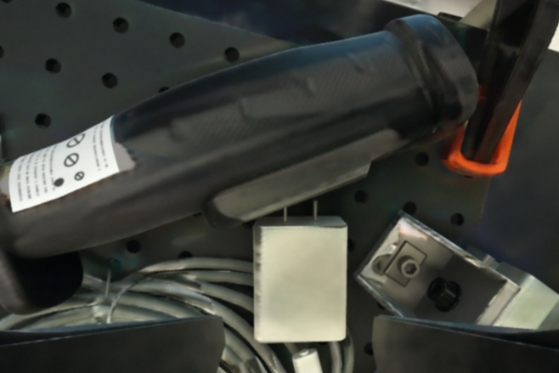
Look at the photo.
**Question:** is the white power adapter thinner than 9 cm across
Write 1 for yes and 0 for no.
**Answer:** 1

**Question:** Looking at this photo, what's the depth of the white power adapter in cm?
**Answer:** 11.6 cm

